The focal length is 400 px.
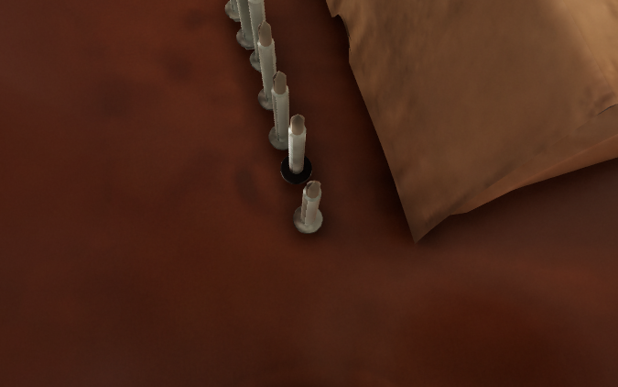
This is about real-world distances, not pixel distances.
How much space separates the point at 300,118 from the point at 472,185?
0.191 feet

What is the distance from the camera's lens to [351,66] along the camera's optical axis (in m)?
0.197

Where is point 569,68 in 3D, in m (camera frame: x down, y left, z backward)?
(-0.026, -0.055, -0.084)

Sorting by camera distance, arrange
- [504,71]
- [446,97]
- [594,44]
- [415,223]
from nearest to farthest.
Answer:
1. [594,44]
2. [504,71]
3. [446,97]
4. [415,223]

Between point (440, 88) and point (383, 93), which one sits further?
point (383, 93)

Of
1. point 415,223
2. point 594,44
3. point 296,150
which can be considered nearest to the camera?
point 594,44

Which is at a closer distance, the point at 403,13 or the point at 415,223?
the point at 403,13

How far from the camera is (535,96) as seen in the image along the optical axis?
9.4 centimetres

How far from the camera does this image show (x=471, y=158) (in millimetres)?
123

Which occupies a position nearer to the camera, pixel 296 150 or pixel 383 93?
pixel 296 150

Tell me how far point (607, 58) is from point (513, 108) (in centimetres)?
2.4

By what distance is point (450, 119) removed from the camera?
0.128m

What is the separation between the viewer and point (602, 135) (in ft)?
0.319

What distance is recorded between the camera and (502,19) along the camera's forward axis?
9.9cm

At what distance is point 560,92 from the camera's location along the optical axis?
0.287ft

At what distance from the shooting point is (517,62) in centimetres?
9.7

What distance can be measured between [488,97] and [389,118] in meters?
0.064

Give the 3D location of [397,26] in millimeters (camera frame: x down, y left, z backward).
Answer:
(-62, -33, -148)

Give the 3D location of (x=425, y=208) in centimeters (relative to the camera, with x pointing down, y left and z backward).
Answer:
(0.6, -4.6, -15.8)

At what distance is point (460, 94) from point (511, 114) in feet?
0.069

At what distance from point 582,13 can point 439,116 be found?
0.053 m

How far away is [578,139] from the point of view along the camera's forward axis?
3.86 inches
